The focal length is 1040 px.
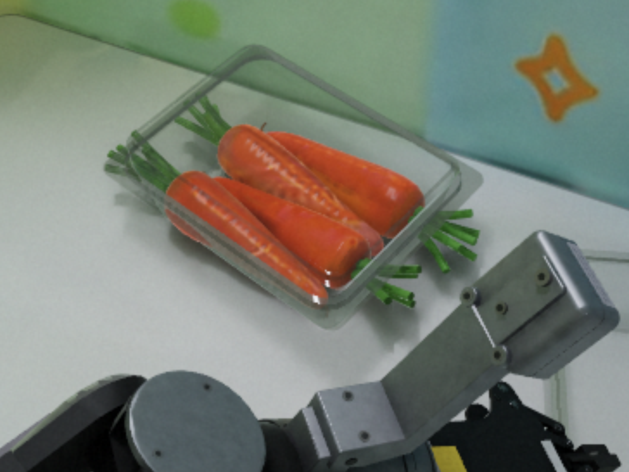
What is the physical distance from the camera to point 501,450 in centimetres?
52.0

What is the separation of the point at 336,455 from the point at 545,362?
0.092 metres

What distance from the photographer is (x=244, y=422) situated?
16.39 inches

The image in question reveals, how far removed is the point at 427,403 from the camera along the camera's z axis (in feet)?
1.386

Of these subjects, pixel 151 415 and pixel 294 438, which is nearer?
pixel 151 415

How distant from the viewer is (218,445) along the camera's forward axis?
40.2cm

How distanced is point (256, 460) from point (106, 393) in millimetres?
65

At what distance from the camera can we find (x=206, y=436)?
0.402m

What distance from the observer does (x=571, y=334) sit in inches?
15.22

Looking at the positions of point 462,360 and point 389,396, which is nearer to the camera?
point 462,360

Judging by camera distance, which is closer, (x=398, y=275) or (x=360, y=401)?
(x=360, y=401)

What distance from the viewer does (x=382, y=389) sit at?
17.43 inches

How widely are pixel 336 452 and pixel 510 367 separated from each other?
79 mm

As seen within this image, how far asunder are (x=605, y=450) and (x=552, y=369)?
0.193 metres

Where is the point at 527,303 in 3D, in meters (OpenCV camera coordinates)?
(0.080, 0.025, 0.394)

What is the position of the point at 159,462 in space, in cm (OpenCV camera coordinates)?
(-5.7, 8.4, 38.3)

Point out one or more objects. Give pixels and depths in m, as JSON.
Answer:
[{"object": "orange carrot", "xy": [472, 237], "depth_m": 0.721}]

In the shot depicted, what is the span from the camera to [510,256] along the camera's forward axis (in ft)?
1.335
